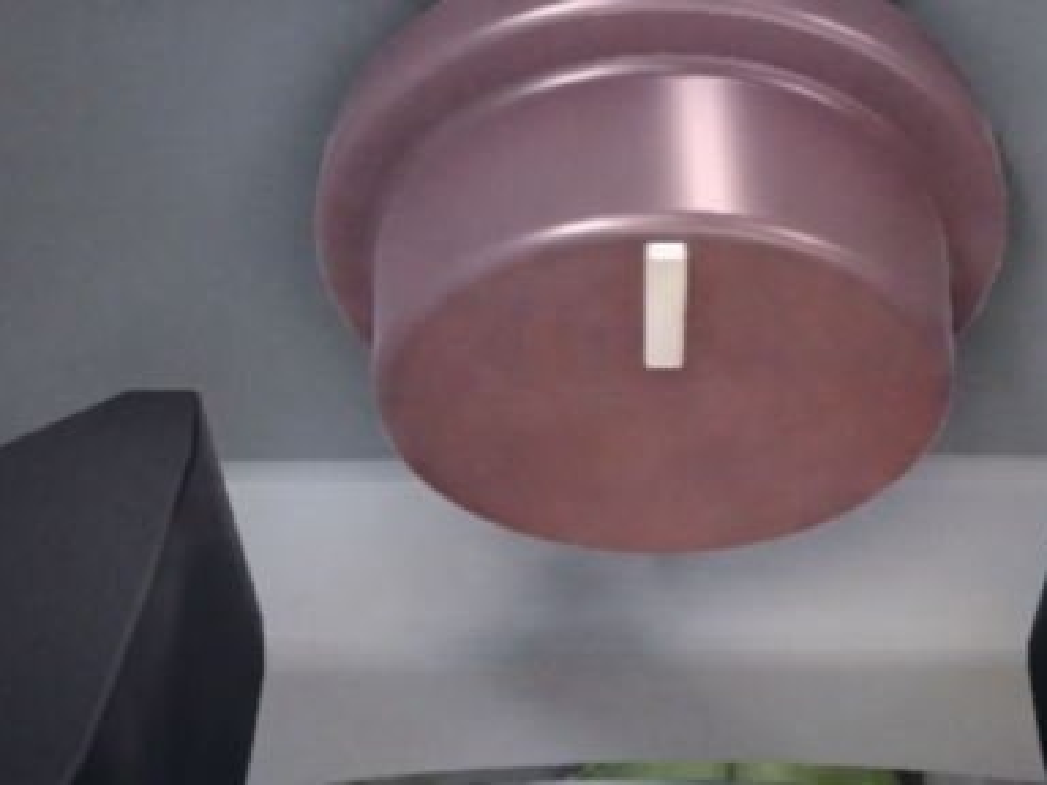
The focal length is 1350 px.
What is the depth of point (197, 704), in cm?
7.6
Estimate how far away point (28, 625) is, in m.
0.067
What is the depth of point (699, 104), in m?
0.079
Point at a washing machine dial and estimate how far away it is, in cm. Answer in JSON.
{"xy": [631, 342], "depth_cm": 8.3}
